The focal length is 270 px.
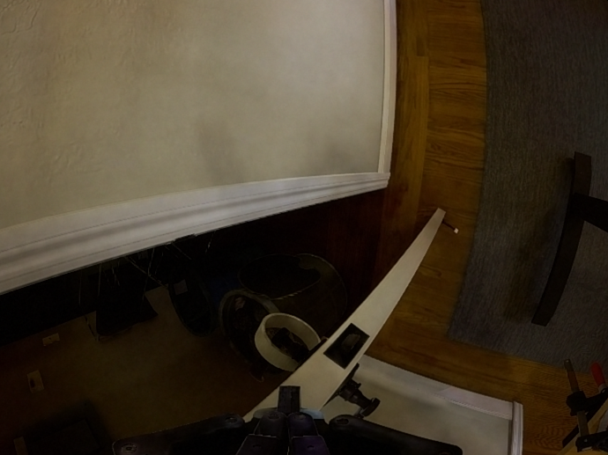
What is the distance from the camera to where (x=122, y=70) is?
220mm

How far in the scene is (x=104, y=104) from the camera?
21.7cm

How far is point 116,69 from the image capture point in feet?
0.704

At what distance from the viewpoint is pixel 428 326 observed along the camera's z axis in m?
1.083

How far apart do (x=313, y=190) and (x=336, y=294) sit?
30.30 inches

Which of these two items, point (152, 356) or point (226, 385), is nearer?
point (226, 385)

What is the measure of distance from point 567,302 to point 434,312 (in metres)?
0.630

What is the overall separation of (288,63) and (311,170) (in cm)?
24.1

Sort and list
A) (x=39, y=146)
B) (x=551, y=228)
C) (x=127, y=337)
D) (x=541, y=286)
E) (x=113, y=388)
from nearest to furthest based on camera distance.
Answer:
1. (x=39, y=146)
2. (x=551, y=228)
3. (x=541, y=286)
4. (x=113, y=388)
5. (x=127, y=337)

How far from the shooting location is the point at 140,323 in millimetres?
1374

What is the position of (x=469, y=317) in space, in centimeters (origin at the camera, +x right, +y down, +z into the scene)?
(72.0, 38.6, 95.8)

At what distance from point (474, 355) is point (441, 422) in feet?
1.130

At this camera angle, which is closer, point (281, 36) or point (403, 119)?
point (281, 36)

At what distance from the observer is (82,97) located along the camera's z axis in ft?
0.630

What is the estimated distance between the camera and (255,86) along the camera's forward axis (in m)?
0.400

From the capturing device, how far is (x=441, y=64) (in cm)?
82.6

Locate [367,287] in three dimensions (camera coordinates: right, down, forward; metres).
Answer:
(0.304, 0.288, 1.236)

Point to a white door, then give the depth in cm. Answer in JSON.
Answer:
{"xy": [342, 351], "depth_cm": 22.3}
